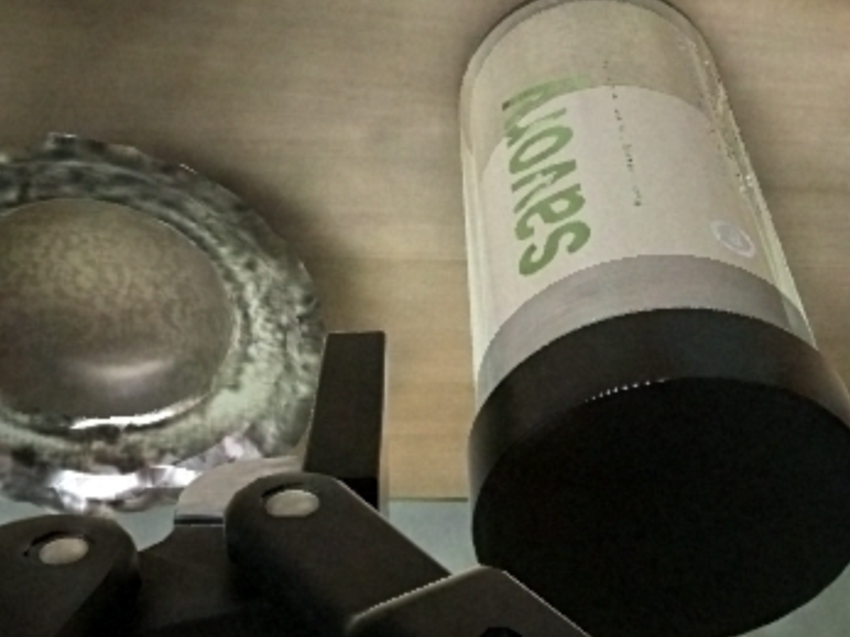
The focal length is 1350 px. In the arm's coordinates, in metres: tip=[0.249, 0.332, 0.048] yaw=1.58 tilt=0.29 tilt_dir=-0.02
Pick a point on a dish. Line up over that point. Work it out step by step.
Dish: at (140, 336)
Spot straight below the gripper: (617, 133)
Error right in the picture ~ -0.090 m
Error up in the picture ~ -0.068 m
Picture right, in the arm's axes = (cos(yaw), sin(yaw)) = (cos(1.58), sin(1.58)) = (-0.009, 1.000)
Picture up, in the arm's axes = (-sin(yaw), cos(yaw)) = (-1.000, -0.009)
Move = error right * picture right + error up * picture up = -0.090 * (-0.009, 1.000) + (-0.068) * (-1.000, -0.009) = (0.069, -0.089) m
New position = tip + move = (0.249, 0.332) + (0.069, -0.089) = (0.318, 0.243) m
Distance to move = sqrt(0.069**2 + (-0.089)**2) = 0.113 m
Lined up already (within 0.02 m)? 0.113 >= 0.02, so no
